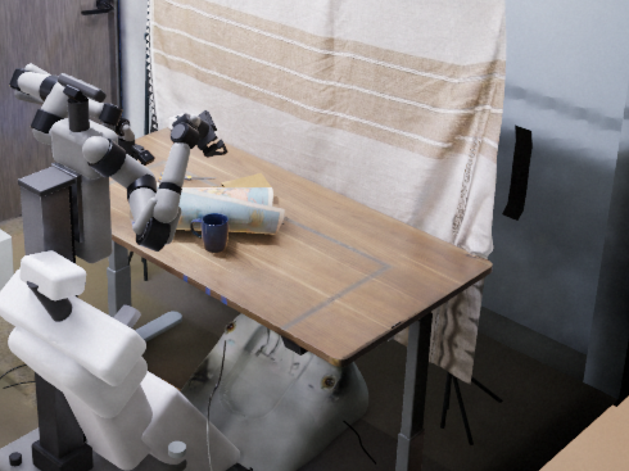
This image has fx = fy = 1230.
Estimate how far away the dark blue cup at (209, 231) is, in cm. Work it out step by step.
Actual size: about 11.8 cm
Opposite edges: (209, 214), (209, 251)
Size in pixels = 251 - 214 = 37 px
Depth = focal length * actual size / size in pixels = 1230 * 11.8 / 37 = 392.3 cm
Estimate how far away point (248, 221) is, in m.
3.88
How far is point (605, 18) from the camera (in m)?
4.43
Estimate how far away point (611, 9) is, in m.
4.40
